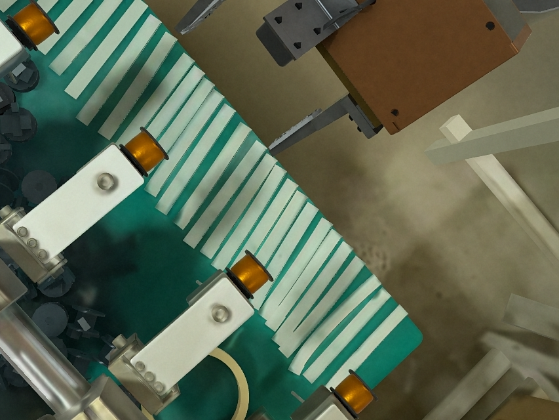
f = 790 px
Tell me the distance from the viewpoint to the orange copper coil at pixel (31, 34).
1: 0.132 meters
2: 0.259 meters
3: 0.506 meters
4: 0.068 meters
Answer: 3
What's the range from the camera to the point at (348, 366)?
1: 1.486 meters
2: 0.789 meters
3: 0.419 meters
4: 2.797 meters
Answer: 2
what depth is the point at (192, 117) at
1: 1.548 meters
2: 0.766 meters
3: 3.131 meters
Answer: 2
